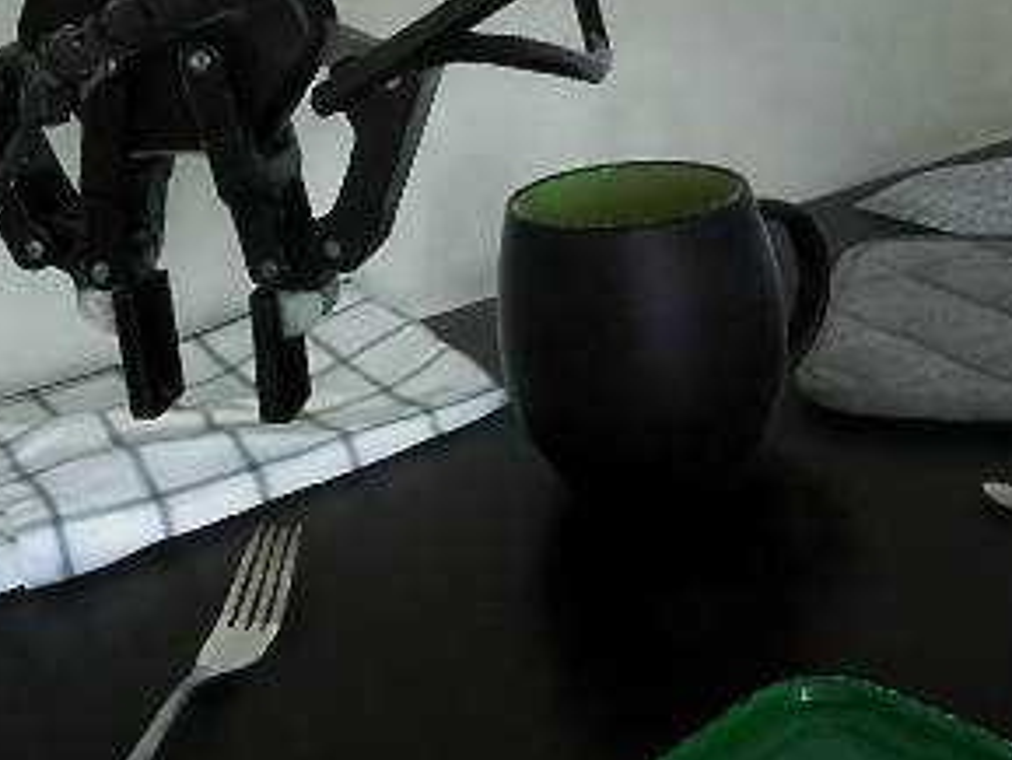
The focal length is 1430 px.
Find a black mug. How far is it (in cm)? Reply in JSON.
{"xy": [653, 351], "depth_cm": 47.3}
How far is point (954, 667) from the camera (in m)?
0.401
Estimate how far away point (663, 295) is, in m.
0.472
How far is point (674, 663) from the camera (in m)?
0.419
